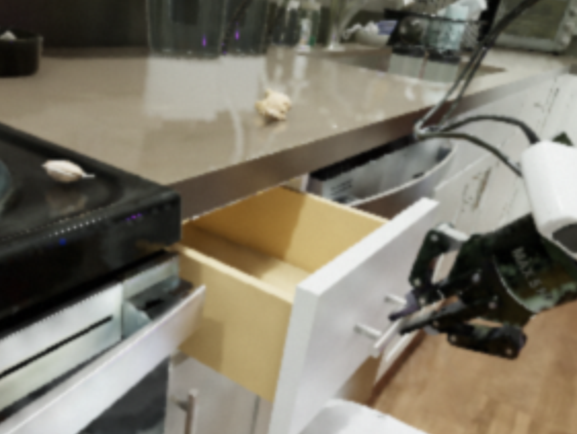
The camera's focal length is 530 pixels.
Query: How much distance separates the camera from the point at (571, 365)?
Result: I'd estimate 198.6 cm.
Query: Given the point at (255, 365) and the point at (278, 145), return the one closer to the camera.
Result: It's the point at (255, 365).
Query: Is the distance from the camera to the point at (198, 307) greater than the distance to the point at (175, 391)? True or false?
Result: false
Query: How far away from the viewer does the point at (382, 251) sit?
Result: I'd estimate 49.3 cm.
